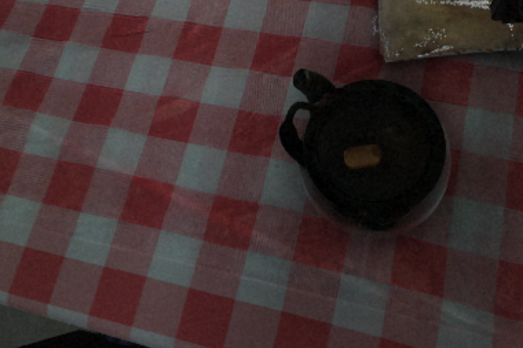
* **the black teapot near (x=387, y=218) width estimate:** 9 cm
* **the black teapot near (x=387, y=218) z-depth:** 23 cm
